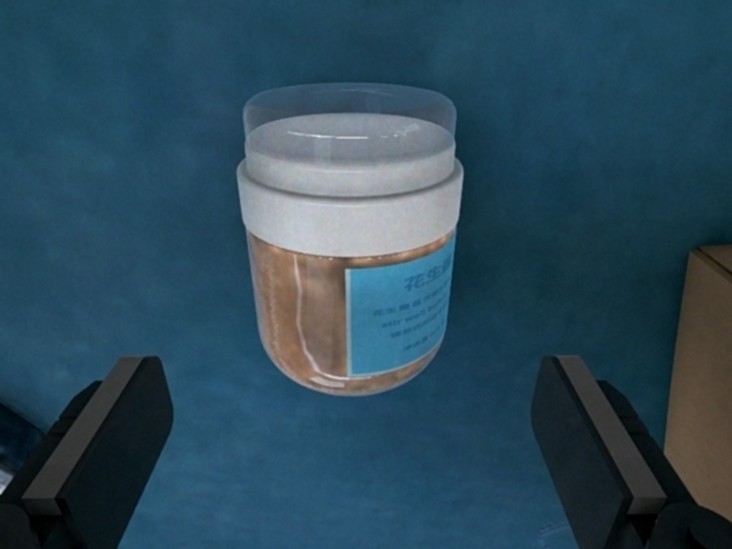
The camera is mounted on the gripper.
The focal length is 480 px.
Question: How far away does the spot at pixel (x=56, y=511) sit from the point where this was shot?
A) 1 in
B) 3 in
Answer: B

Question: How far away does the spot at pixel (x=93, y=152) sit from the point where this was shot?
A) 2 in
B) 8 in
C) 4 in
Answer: B

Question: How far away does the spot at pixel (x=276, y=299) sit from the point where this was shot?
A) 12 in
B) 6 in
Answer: B

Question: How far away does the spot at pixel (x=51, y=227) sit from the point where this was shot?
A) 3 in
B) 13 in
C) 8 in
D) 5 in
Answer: C

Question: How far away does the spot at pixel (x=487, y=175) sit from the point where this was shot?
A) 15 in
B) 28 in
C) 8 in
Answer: C

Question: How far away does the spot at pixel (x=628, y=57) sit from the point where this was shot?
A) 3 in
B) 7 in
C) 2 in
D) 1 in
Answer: B

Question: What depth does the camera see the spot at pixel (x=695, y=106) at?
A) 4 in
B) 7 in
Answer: B

